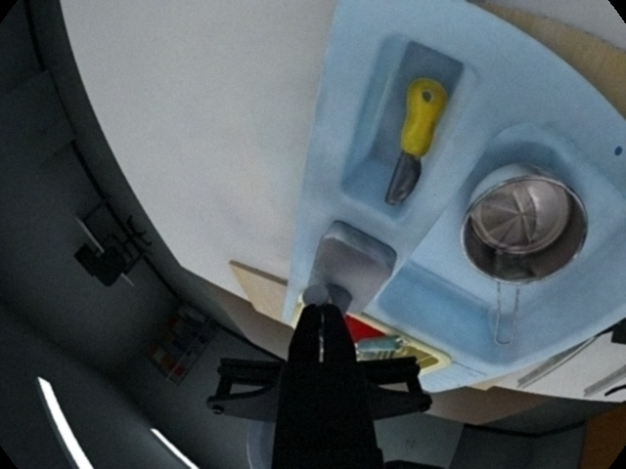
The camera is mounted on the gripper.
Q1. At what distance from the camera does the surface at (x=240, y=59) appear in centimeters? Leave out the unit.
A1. 21.5

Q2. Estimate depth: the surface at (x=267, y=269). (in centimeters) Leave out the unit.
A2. 49.8

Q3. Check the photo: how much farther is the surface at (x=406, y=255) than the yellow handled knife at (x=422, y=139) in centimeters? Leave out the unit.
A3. 3.2

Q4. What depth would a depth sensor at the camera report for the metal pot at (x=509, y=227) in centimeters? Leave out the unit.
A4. 16.6

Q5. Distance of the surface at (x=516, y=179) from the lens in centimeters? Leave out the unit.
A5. 11.7

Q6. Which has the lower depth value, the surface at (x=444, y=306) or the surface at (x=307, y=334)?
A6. surface at (x=307, y=334)

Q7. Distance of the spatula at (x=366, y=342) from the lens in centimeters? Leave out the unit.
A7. 24.9

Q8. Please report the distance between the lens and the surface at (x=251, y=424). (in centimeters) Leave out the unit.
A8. 12.8

